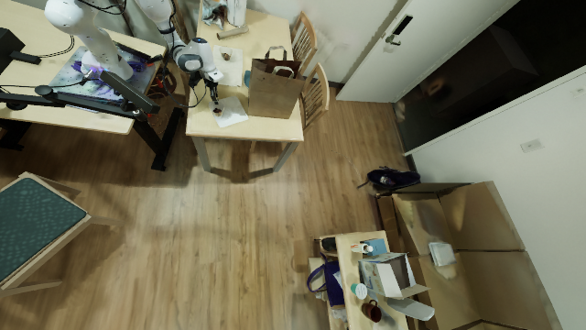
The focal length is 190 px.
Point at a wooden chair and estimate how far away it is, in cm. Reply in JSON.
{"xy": [326, 99], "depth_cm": 143.8}
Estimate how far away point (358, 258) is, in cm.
152.1
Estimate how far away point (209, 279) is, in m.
1.536
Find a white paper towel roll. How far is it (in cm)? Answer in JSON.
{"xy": [239, 13], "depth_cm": 146.8}
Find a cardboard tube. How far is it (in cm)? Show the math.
Position in the image: (240, 29)
Edge pixels: (217, 36), (248, 28)
Size in the image = sqrt((248 - 217)**2 + (36 - 28)**2) = 32 px
Actual size ~ 27.0 cm
Distance = focal length * actual size / size in the image = 190 * 27.0 / 32 = 160.3 cm
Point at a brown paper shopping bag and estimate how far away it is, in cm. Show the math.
Position in the image: (280, 83)
Edge pixels: (273, 118), (281, 45)
Size in the image = sqrt((281 - 273)**2 + (118 - 45)**2) = 73 px
Actual size ~ 44.6 cm
Distance = focal length * actual size / size in the image = 190 * 44.6 / 73 = 116.1 cm
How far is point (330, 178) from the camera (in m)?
2.226
